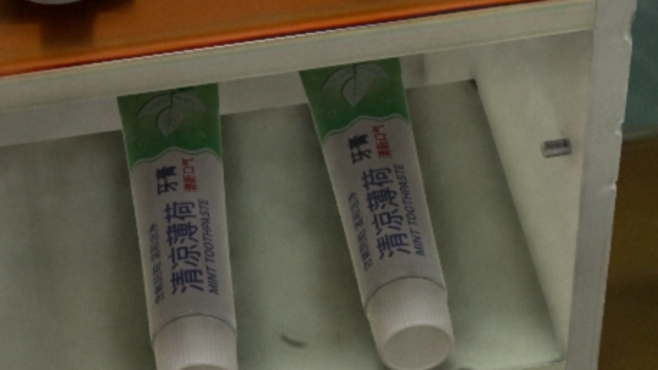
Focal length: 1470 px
(1) Give me the depth of the point at (581, 240).
Solution: 17.1 inches
(2) Tell me the distance between the camera and the point at (597, 174).
Solution: 16.3 inches
(3) I want the one farther from the camera, the point at (313, 121) or the point at (376, 55).
Solution: the point at (313, 121)
(4) Does the point at (75, 39) or the point at (495, 294) sit farther from the camera?
Solution: the point at (495, 294)
(5) What is the distance between the camera and the point at (49, 2)?
Solution: 14.6 inches
